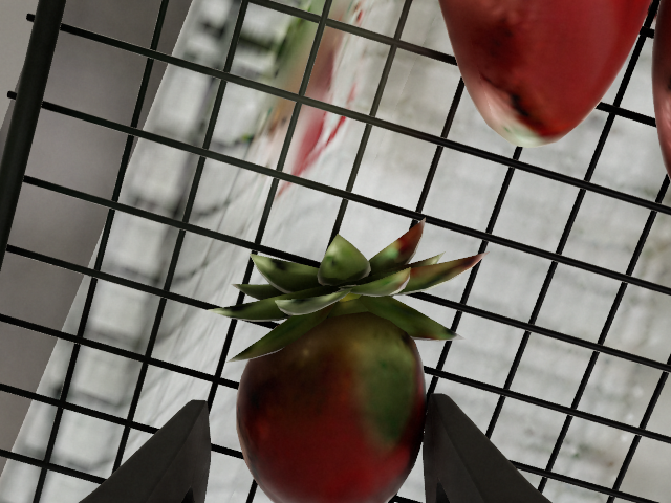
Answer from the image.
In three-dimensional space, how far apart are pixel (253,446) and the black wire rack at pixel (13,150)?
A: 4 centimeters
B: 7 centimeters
B
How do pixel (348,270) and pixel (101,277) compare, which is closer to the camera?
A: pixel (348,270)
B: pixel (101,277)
A
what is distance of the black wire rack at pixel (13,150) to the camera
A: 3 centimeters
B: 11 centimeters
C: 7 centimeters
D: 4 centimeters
B
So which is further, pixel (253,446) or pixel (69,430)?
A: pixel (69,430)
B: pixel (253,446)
A
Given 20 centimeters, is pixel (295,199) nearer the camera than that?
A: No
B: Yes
B
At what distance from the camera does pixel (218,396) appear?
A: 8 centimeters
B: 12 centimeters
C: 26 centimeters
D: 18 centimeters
D
